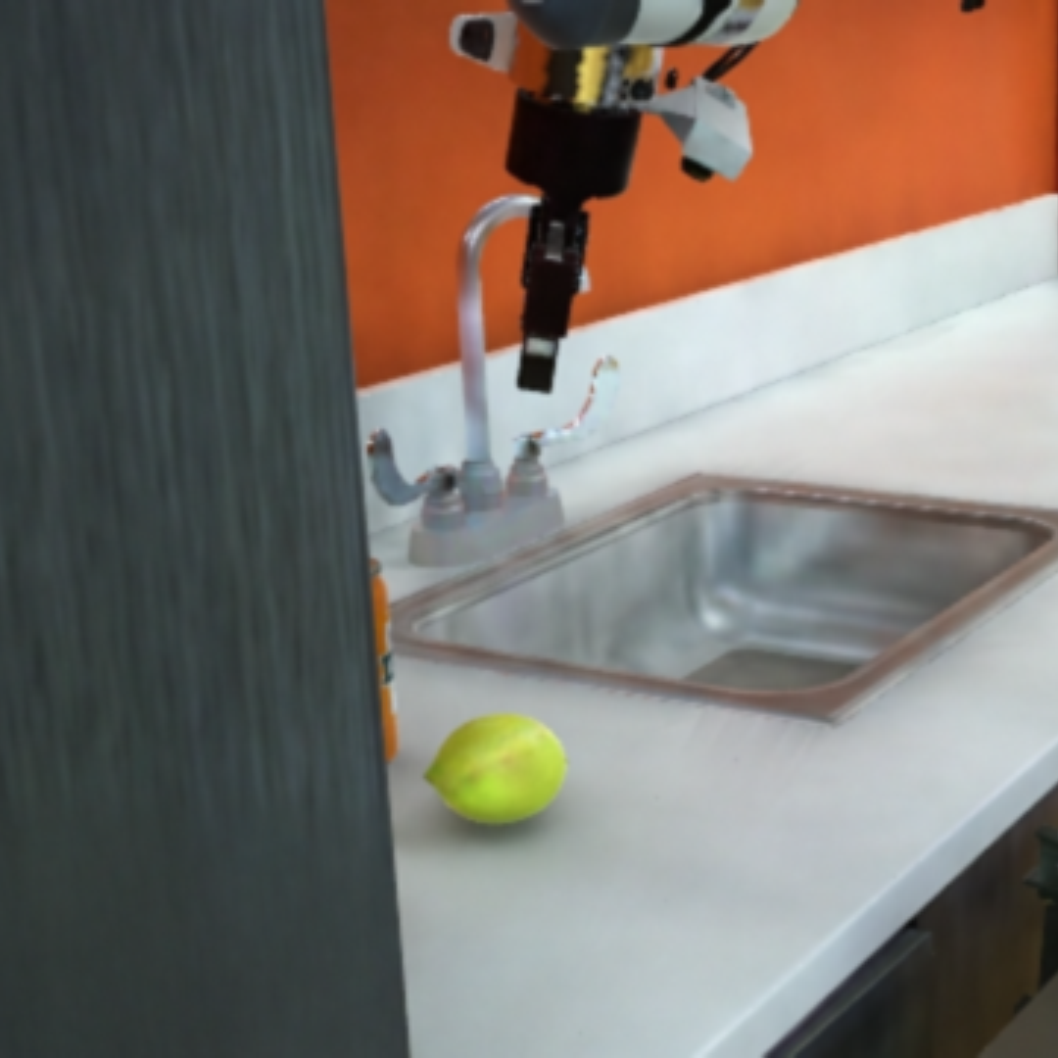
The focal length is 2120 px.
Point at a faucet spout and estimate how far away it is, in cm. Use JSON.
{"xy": [468, 371], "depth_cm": 148.8}
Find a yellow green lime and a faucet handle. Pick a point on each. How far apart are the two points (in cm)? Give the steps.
Yellow green lime: at (480, 786), depth: about 98.7 cm
Faucet handle: at (380, 462), depth: about 137.4 cm
Difference across the image: about 19.5 cm
Depth difference = 137.4 - 98.7 = 38.7 cm
Total distance = sqrt(difference across the image^2 + depth difference^2) = sqrt(19.5^2 + 38.7^2) = 43.3 cm
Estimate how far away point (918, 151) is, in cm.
234.8
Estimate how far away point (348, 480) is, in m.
0.561
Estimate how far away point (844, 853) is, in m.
0.970
